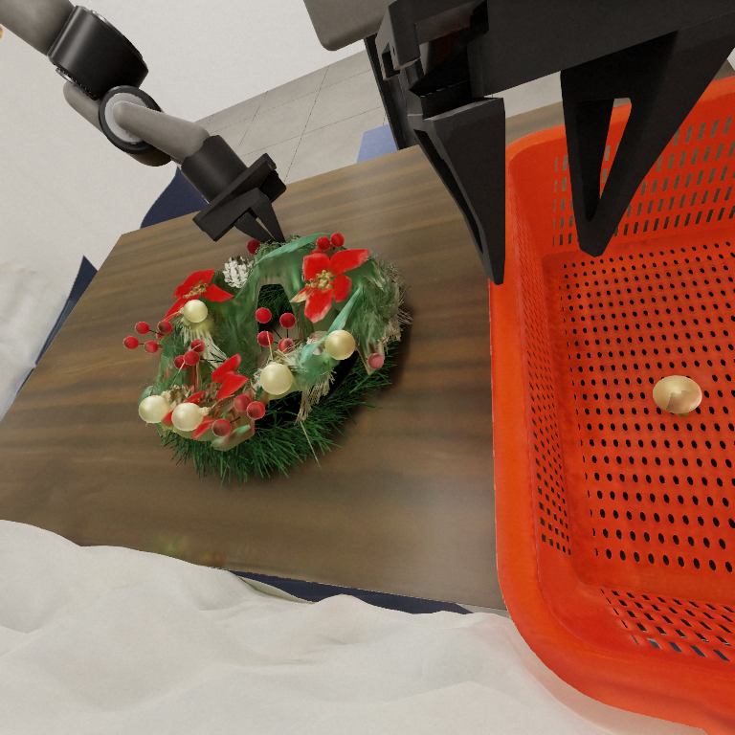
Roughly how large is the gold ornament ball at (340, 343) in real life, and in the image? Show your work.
Real span ≈ 2.4 cm
Edges: (329, 355), (350, 334)
Apparent span = √((350 − 329)² + (355 − 334)²) = 30 px
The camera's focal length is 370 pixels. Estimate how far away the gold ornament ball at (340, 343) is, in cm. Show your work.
Depth = focal length × real span / apparent span = 370 × 2.4 / 30 = 29.6 cm
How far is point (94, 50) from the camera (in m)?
0.330
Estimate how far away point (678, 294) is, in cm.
28.0
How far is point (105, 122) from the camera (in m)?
0.349
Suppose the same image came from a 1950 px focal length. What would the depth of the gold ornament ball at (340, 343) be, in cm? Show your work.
Depth = focal length × real span / apparent span = 1950 × 2.4 / 30 = 156.0 cm
